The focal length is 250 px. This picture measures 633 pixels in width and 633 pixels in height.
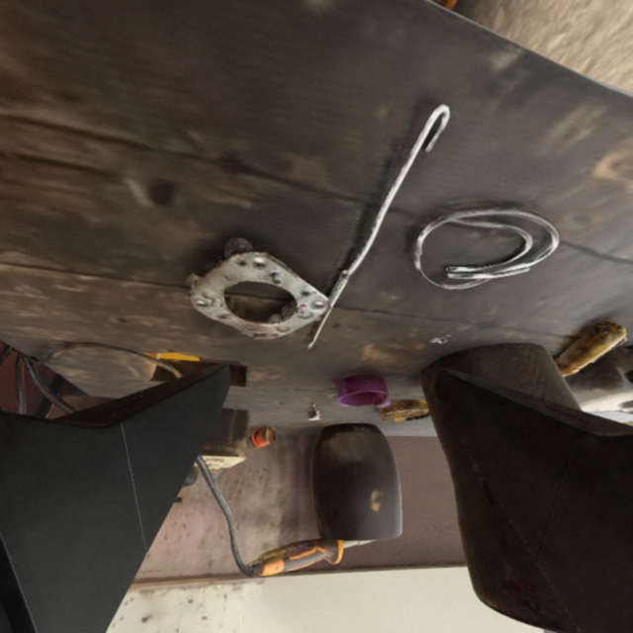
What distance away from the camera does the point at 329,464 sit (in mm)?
400

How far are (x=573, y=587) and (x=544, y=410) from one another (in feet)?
0.12

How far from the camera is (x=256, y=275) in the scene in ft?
0.37

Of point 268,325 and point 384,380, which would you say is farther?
point 384,380

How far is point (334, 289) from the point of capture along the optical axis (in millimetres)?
137

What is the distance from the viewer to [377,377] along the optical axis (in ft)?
0.82

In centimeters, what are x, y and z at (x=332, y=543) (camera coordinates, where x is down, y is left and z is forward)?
(34.1, -2.4, 37.4)

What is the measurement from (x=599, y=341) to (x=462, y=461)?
12.9 cm

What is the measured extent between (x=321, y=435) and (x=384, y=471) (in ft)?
0.38

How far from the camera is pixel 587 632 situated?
51 millimetres

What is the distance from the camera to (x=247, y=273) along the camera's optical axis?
0.11 meters

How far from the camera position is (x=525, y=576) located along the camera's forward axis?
0.463 ft

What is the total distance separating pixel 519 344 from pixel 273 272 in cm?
20.9

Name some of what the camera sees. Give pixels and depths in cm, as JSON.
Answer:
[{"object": "soldering iron cord", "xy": [218, 496], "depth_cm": 27.8}, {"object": "purple plastic cap", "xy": [376, 385], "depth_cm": 24.3}, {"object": "grey metal plate", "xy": [217, 282], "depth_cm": 11.7}, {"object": "thin silver wire rod", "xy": [436, 113], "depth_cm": 7.2}, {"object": "dark round container", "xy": [363, 495], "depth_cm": 36.7}]

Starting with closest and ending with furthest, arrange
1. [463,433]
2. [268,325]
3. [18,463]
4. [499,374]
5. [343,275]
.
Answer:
[18,463] < [463,433] < [343,275] < [268,325] < [499,374]

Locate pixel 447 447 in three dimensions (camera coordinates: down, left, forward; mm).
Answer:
(109, -109, 208)

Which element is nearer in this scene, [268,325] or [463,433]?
[463,433]

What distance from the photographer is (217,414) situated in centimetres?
9.1
